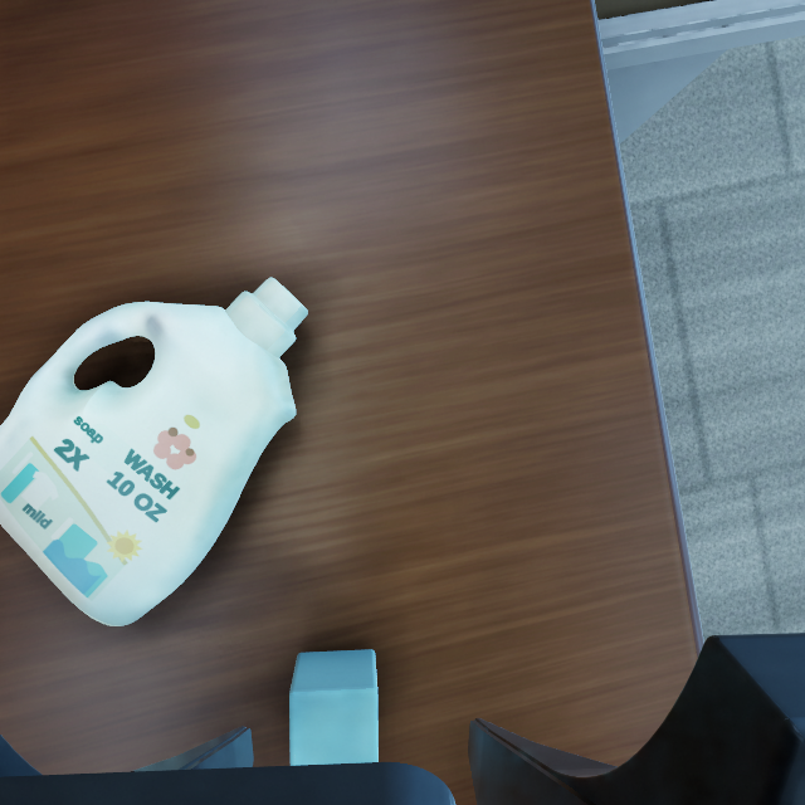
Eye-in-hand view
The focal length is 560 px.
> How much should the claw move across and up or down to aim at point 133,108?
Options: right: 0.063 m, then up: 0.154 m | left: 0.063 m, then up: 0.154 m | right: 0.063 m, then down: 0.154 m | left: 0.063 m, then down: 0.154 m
left: 0.063 m, then up: 0.154 m
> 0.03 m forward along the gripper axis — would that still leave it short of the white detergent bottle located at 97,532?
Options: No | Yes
No
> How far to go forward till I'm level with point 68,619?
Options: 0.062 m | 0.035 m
0.035 m
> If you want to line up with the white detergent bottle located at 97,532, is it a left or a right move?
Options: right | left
left
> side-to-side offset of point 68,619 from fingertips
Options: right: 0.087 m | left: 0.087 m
left: 0.087 m
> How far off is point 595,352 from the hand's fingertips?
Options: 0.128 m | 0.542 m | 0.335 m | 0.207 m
0.128 m
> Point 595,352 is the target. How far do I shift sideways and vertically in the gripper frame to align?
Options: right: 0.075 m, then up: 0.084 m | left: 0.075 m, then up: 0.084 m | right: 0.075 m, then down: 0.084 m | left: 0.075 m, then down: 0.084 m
right: 0.075 m, then up: 0.084 m
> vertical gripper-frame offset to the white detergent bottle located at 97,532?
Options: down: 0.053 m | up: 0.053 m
up: 0.053 m
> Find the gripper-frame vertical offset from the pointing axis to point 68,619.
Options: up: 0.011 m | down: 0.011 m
up: 0.011 m
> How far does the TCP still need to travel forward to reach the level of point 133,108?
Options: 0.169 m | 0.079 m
0.079 m
